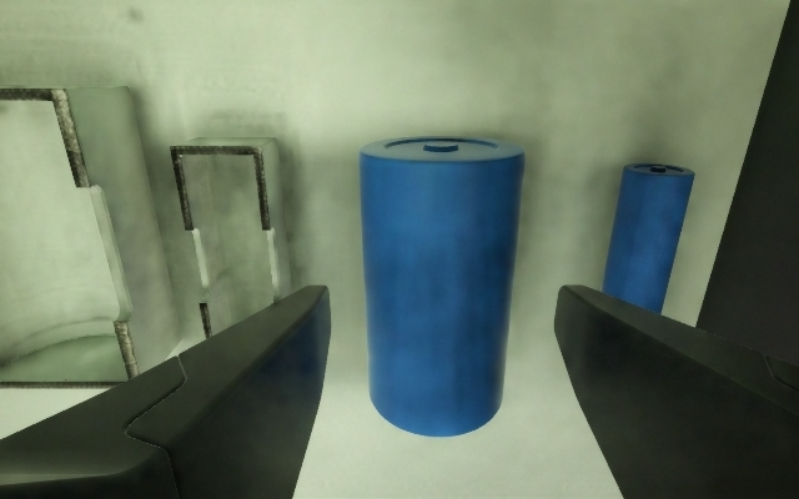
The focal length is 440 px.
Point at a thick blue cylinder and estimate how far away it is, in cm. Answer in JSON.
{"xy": [455, 333], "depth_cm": 8.3}
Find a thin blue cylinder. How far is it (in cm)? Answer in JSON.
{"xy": [649, 233], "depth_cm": 9.6}
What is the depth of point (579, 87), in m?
0.10
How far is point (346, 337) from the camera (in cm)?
12.2
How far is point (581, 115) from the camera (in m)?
0.10
